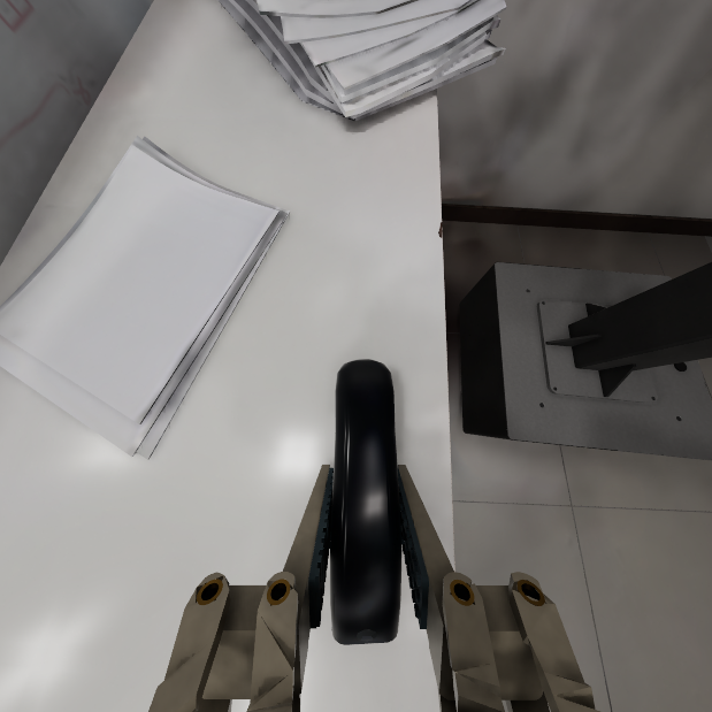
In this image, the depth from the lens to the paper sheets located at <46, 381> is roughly 18 cm.
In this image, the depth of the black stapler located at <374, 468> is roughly 10 cm.
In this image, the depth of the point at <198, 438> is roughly 17 cm.
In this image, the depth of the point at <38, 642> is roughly 14 cm.
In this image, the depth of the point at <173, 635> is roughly 14 cm.
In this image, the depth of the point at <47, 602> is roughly 14 cm.
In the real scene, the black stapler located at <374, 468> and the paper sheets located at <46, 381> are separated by 25 cm, point to point.
